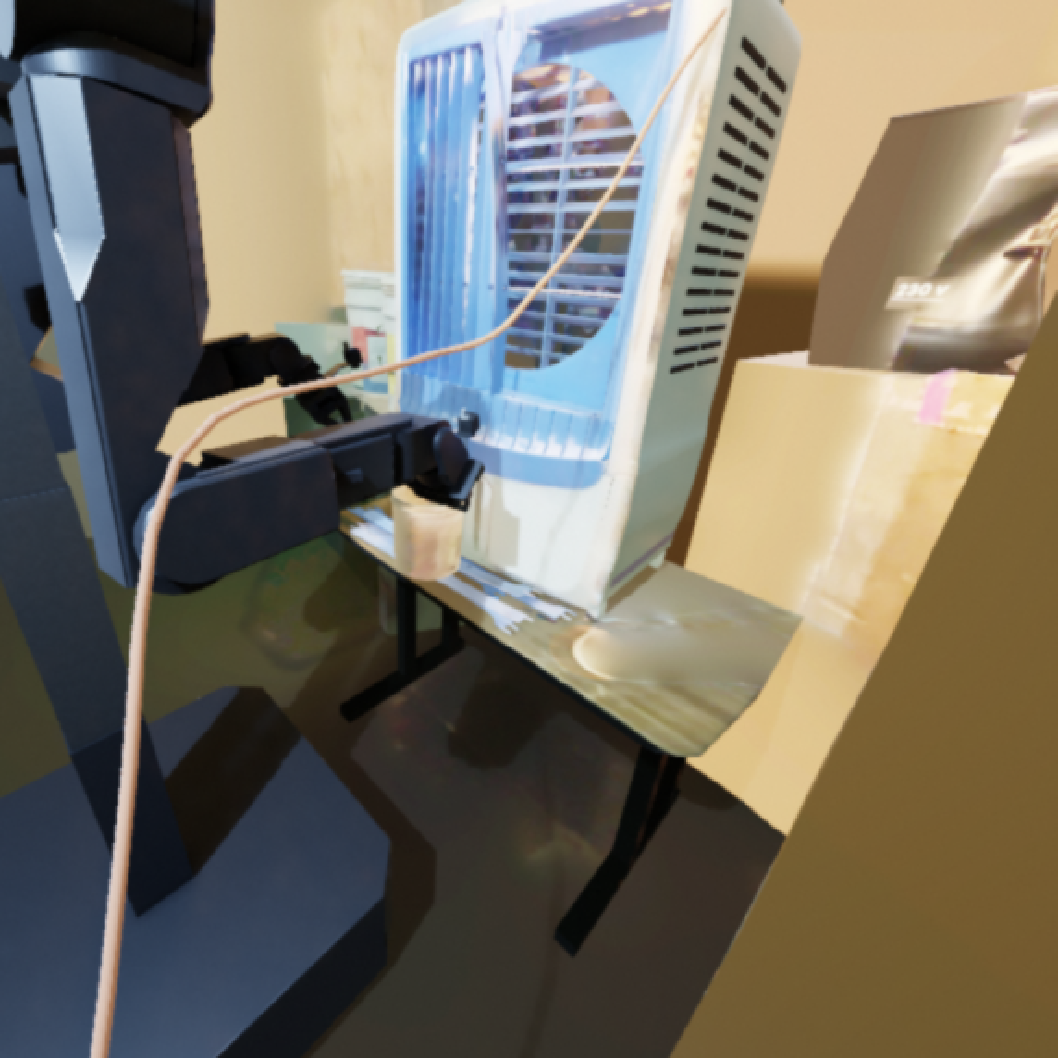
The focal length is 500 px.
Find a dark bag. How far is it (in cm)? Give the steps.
Position in the image: (959, 176)
Edges: (926, 373), (946, 107)
Span in pixels = √((946 - 926)² + (373 - 107)²) = 267 px
True span ≈ 37.7 cm
Distance = focal length × true span / span in pixels = 500 × 37.7 / 267 = 70.6 cm
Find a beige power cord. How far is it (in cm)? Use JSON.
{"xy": [108, 981], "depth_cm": 21.1}
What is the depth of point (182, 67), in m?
0.332
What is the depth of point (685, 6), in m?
0.532
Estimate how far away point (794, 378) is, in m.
0.885
